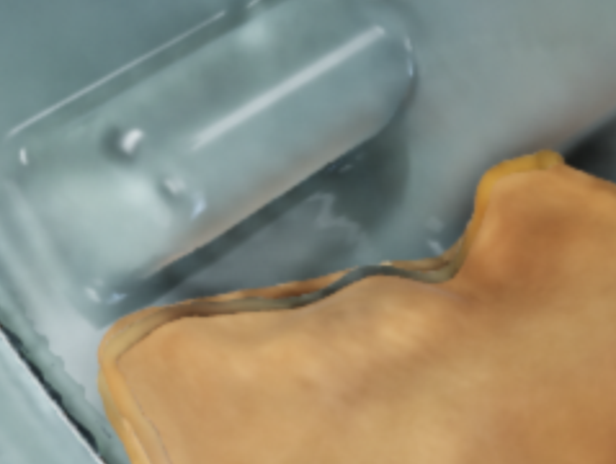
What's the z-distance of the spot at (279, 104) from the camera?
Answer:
19.8 cm
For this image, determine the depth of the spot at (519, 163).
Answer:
21.0 cm
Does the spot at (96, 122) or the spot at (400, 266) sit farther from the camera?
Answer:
The spot at (400, 266)
